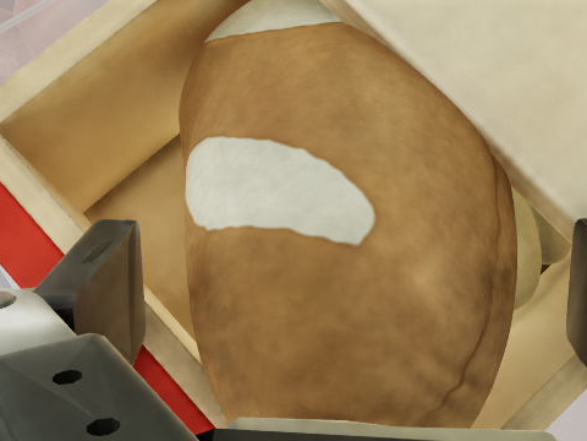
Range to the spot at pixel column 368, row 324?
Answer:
0.119 m
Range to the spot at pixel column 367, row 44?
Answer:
0.146 m
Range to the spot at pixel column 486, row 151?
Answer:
0.141 m
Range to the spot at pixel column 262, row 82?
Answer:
0.149 m
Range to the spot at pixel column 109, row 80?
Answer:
0.170 m
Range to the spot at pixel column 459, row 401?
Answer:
0.124 m
